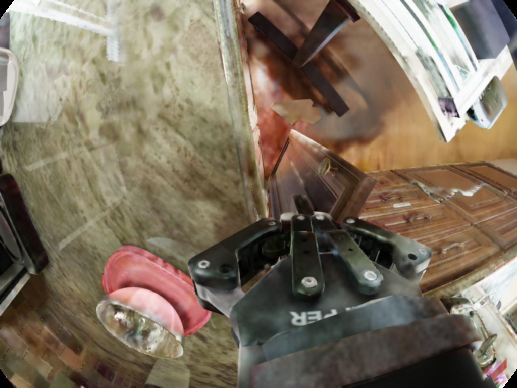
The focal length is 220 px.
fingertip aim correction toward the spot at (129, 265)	left: 19.1 cm, down: 9.3 cm
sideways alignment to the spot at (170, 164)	left: 11.2 cm
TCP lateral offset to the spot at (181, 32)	left: 9.8 cm
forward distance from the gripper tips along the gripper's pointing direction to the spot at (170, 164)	2.4 cm
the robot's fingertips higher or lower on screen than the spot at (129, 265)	higher
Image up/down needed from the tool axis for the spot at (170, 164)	up
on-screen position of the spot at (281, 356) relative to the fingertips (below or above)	below
